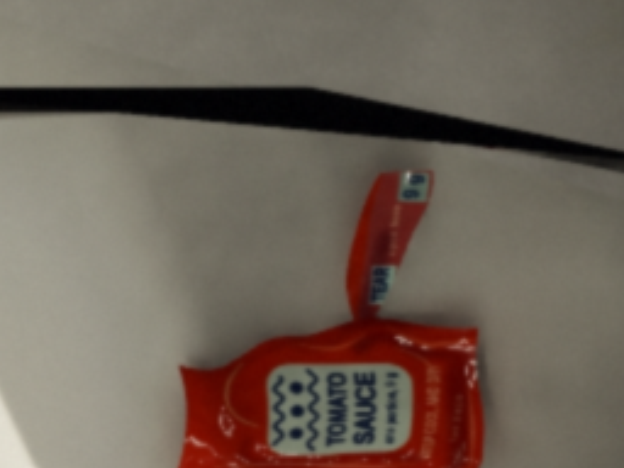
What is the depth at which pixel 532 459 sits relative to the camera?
0.191m

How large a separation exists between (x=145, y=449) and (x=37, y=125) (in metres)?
0.076

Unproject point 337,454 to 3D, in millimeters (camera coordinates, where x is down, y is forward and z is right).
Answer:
(49, 181, 5)

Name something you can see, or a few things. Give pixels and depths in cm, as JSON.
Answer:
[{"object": "red sachet", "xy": [344, 418], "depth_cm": 17.9}]

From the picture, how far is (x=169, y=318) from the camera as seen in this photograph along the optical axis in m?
0.179

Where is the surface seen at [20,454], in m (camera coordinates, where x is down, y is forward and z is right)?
(0.050, 0.179, -0.066)

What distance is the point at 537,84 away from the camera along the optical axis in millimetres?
180

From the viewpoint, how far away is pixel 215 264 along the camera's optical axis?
17.9 centimetres

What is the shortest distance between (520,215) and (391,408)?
5.1 centimetres

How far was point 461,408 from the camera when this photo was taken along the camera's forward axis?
181 mm

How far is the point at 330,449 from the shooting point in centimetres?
18.0

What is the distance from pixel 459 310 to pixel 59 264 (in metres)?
0.089

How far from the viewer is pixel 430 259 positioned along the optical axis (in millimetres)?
183

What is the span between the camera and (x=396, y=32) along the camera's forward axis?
0.176 m

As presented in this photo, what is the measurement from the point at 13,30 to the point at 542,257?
12.5 centimetres
